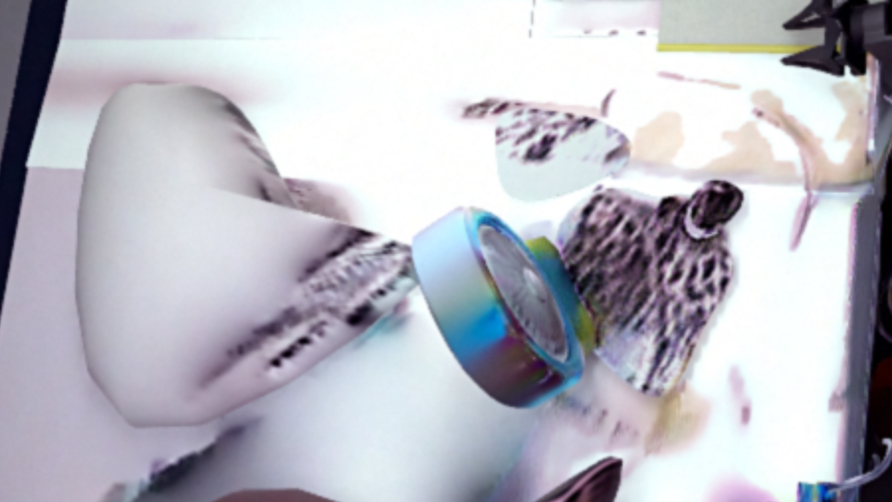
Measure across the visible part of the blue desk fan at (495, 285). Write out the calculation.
Physical span ≈ 26.1 cm
Opposite edges: (456, 206), (552, 398)
Span in the image = √((552 − 456)² + (398 − 206)²) = 215 px
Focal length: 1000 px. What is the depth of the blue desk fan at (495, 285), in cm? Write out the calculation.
Distance from the camera = focal length × physical span / span in the image = 1000 × 26.1 / 215 = 121.4 cm
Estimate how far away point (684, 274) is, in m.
1.31
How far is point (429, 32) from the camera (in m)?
1.52
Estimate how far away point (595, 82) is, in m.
1.43
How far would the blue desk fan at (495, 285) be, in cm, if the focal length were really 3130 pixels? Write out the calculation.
Distance from the camera = focal length × physical span / span in the image = 3130 × 26.1 / 215 = 380.0 cm
